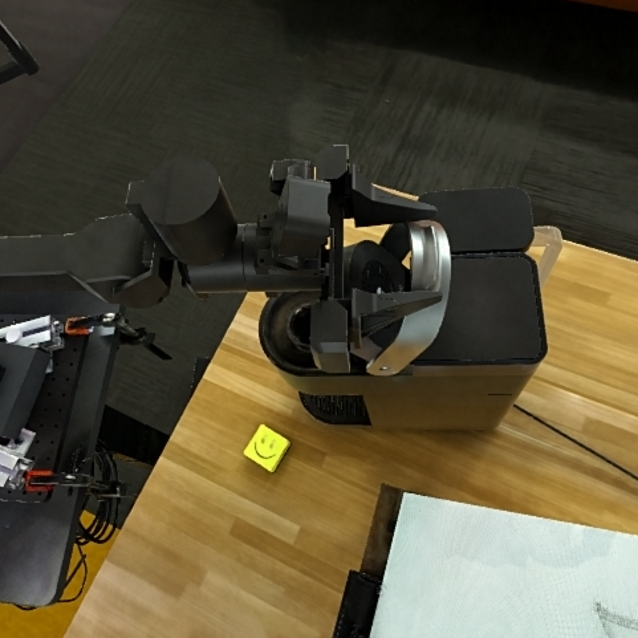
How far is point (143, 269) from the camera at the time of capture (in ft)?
1.506

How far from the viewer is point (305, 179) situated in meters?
0.409

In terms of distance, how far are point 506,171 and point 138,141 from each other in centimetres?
131.4

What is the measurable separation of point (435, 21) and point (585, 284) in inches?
63.80

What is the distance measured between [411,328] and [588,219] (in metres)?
1.476

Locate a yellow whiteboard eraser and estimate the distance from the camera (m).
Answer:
(267, 443), 0.841 m

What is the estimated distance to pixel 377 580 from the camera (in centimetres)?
58.4

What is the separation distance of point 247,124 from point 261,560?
1.651 meters

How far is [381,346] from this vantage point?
20.87 inches

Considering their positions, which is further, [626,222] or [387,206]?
[626,222]

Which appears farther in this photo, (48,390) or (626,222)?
(626,222)

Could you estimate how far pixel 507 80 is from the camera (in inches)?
77.46

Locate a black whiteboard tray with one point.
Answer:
[354, 612]

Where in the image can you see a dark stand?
(381, 524)

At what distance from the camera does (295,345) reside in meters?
0.624

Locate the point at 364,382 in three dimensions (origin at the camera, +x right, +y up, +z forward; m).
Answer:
(0.048, -0.068, 0.618)

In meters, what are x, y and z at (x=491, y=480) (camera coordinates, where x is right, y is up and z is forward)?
(0.238, -0.223, 0.798)

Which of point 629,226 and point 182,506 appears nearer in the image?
point 182,506

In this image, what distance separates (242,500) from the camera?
837mm

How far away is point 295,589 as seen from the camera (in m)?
0.782
